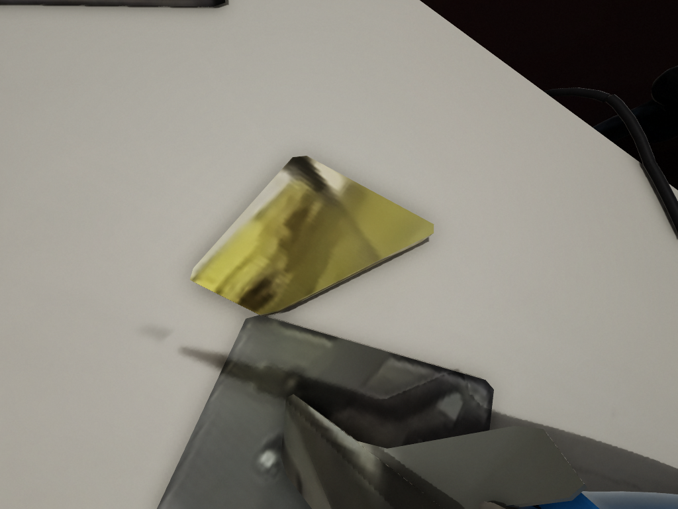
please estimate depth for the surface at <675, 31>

Roughly 46 cm.

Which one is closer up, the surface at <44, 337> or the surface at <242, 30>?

The surface at <44, 337>, it seems.

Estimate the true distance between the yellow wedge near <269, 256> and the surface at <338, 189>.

Around 3 cm, point to point.

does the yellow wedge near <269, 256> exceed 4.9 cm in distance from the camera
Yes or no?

Yes.

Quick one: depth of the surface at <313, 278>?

Around 8 cm.

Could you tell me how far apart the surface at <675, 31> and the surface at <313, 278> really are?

Estimated: 79 cm.

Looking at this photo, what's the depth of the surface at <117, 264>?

The surface at <117, 264> sits about 8 cm away.

